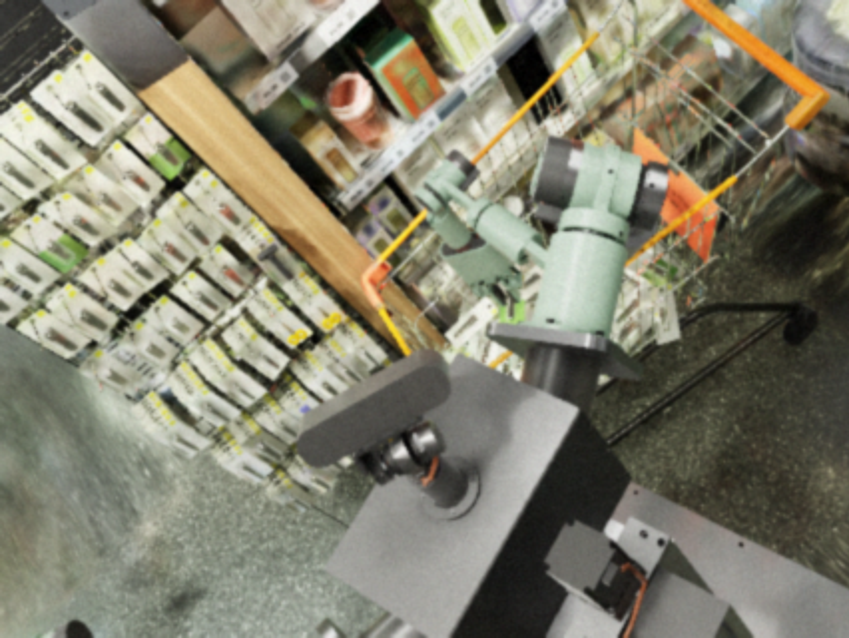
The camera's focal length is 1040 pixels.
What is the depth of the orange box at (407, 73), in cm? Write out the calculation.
Real size ≈ 10.0 cm
Edge pixels: (384, 89), (426, 60)
Apparent size = √((426 - 384)² + (89 - 60)²) = 51 px
Distance from the camera = focal length · real size / apparent size = 1040 · 10.0 / 51 = 203.9 cm
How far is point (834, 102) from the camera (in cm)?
237.1
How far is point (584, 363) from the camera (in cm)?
117.7
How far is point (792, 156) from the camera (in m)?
2.653
